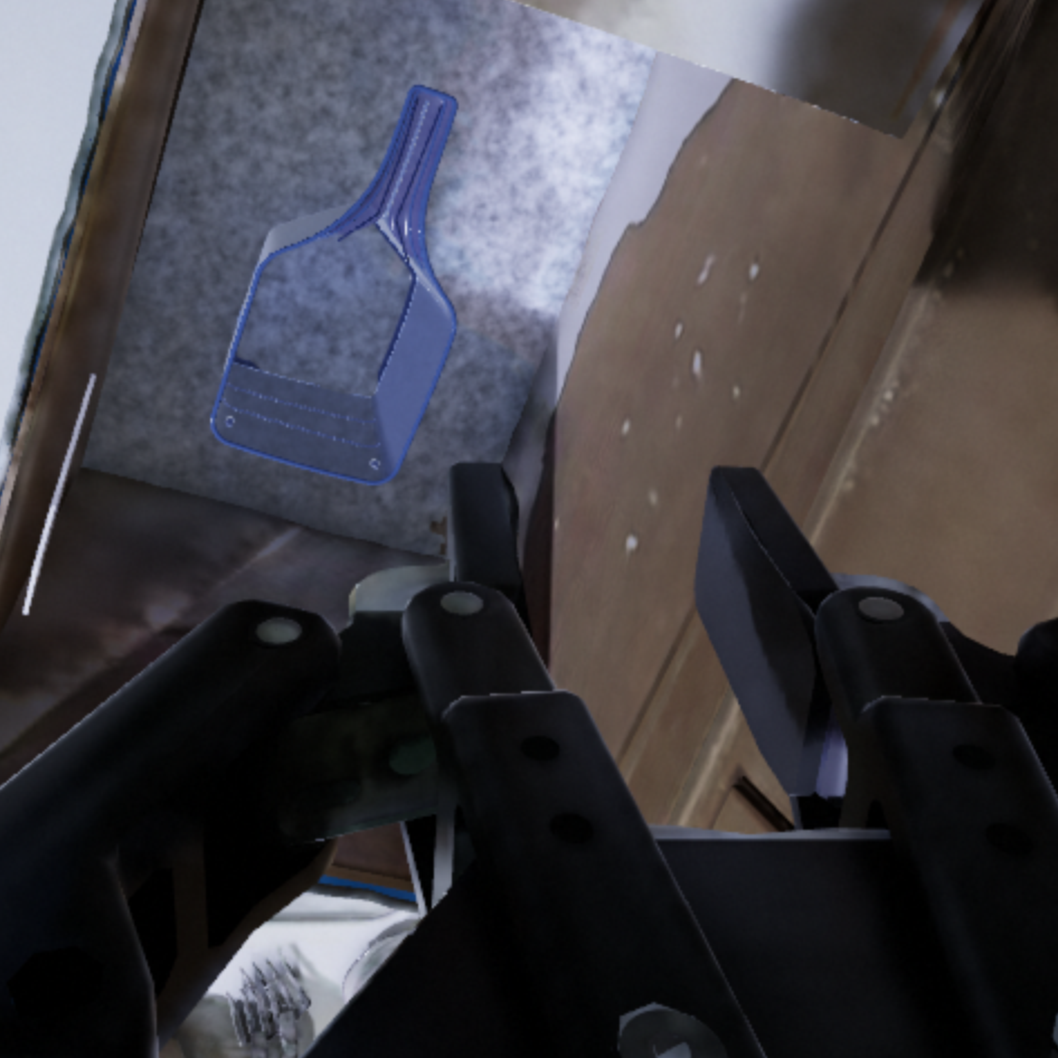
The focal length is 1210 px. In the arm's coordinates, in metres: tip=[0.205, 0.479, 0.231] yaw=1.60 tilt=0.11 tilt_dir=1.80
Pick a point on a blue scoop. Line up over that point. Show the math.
Blue scoop: at (419, 338)
Spot straight below the gripper: (409, 219)
Offset right in the image ≈ 0.009 m
Offset up in the image ≈ -0.048 m
Image right, in the arm's axes = (cos(yaw), sin(yaw)) = (cos(1.60), sin(1.60)) = (-0.029, 1.000)
Image up, in the arm's axes = (-sin(yaw), cos(yaw)) = (-1.000, -0.029)
Move = offset right * image right + offset up * image up = 0.009 * (-0.029, 1.000) + (-0.048) * (-1.000, -0.029) = (0.048, 0.010) m
New position = tip + move = (0.205, 0.479) + (0.048, 0.010) = (0.253, 0.489) m
Length of the move = sqrt(0.048^2 + 0.010^2) = 0.049 m
Lined up before the move (within 0.02 m)? 0.049 >= 0.02, so no
